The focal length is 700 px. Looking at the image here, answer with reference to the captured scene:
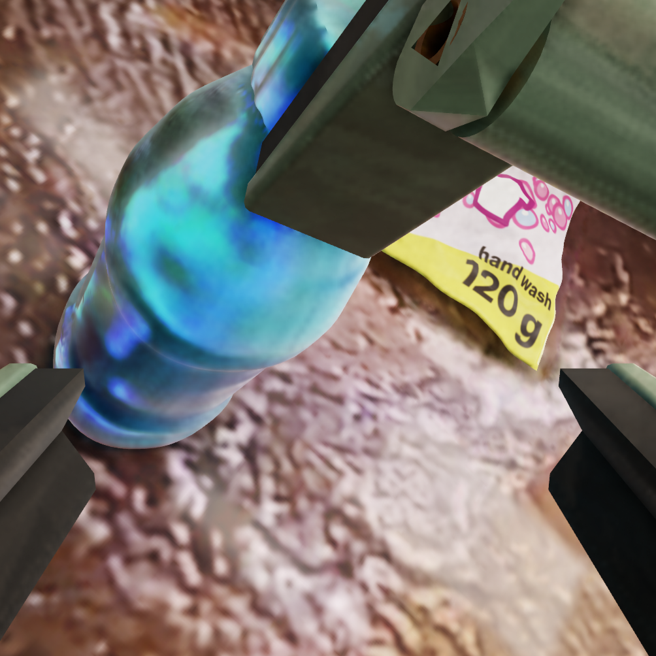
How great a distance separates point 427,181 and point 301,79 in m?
0.025

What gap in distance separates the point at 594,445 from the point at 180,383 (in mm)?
98

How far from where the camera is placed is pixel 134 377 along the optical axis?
170mm

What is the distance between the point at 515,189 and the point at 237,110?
0.783ft

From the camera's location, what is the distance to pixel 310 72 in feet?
0.316

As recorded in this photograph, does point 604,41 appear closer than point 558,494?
Yes

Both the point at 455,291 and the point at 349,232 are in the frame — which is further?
the point at 455,291

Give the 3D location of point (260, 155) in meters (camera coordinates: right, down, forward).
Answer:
(-0.010, -0.026, 0.106)

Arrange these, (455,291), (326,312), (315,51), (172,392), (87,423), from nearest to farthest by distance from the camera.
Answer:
(315,51) < (326,312) < (172,392) < (87,423) < (455,291)

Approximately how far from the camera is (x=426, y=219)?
0.320 feet

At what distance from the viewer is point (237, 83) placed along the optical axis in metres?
0.120

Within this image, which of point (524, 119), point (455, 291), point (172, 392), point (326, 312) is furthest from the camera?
point (455, 291)

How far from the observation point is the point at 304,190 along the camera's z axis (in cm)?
9.6

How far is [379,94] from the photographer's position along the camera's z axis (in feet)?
0.247

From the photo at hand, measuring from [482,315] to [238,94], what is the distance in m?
0.204

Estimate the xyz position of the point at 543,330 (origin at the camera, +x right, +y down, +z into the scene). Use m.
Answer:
(0.099, 0.001, 0.321)

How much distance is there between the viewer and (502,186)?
326mm

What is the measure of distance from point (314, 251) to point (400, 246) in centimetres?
17.4

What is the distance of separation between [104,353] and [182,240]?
0.195ft

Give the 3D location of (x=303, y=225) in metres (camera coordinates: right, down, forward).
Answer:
(-0.004, -0.015, 0.105)

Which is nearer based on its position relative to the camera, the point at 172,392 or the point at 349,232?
the point at 349,232

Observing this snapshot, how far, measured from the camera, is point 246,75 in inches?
4.72

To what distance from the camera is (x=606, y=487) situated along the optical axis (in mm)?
99
